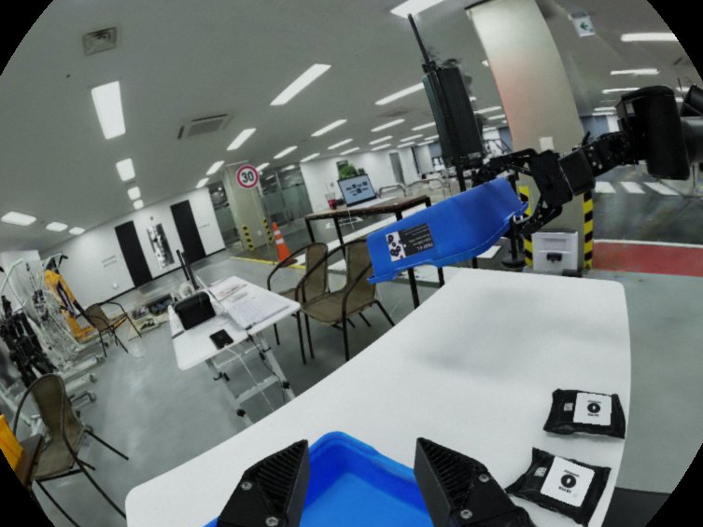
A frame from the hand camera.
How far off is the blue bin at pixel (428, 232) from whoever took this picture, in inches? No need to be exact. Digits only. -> 14
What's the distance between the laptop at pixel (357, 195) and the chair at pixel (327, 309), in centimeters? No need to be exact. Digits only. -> 87
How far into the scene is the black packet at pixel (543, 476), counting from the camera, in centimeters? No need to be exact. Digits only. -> 20
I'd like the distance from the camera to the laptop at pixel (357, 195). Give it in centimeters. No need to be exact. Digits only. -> 200
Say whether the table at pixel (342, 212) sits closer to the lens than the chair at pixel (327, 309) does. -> no
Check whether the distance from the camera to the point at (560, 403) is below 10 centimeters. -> no
